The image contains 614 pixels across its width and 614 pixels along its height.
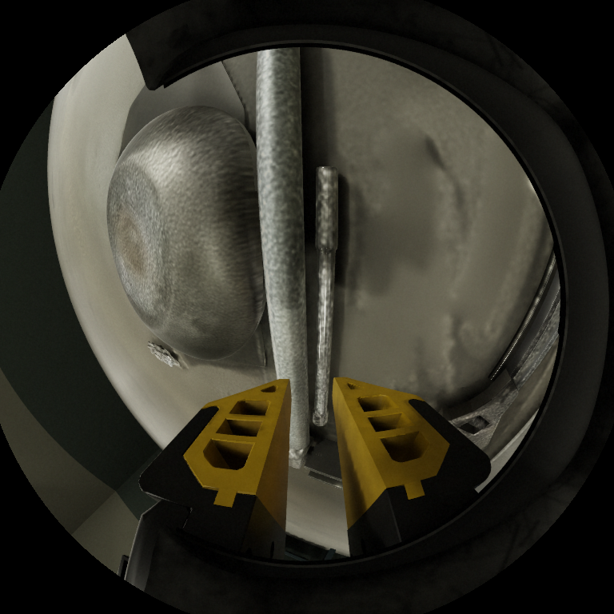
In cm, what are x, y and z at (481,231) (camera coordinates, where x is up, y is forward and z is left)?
(3.7, 8.4, -8.7)

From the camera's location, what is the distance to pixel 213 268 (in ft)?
0.39

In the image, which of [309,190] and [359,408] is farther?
[309,190]

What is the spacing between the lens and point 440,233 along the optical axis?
0.10 m

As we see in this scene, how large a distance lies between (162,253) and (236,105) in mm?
108

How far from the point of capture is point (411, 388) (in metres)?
0.14

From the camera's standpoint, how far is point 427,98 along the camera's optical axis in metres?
0.07

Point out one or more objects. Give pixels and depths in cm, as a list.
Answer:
- rounded metal dome [167,273]: 11.9 cm
- long pin punch [331,178]: 9.8 cm

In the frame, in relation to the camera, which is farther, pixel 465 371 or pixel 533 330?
pixel 465 371

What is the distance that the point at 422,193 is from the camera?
3.58 inches

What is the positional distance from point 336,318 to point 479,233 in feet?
0.33

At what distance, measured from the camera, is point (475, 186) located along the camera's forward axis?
0.252 feet

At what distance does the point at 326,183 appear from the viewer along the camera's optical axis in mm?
99

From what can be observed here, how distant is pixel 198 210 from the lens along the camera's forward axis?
10.1cm

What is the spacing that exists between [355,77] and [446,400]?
211 mm

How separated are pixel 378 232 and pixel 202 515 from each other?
4.96 inches

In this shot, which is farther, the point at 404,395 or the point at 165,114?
the point at 165,114

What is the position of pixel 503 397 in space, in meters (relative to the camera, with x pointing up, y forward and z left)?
(-0.057, 0.096, -0.124)
